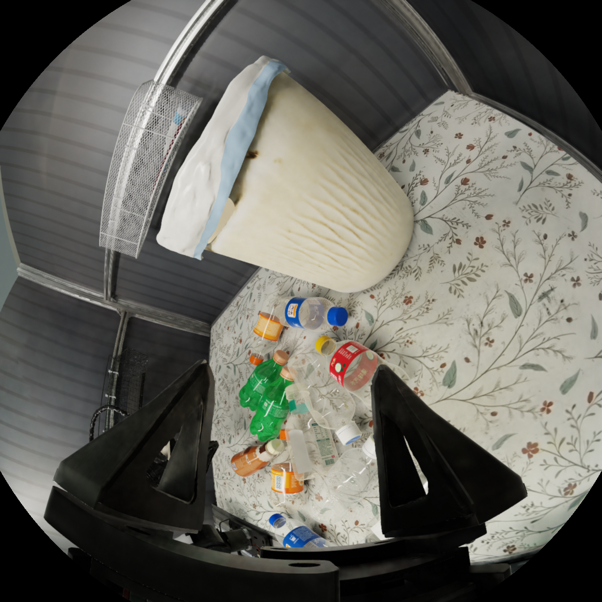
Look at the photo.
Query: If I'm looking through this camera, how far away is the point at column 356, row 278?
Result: around 332 millimeters
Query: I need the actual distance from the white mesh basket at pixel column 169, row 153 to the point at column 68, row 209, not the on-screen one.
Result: around 455 millimeters
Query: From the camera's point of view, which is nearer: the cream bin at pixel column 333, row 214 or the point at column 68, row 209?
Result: the cream bin at pixel column 333, row 214
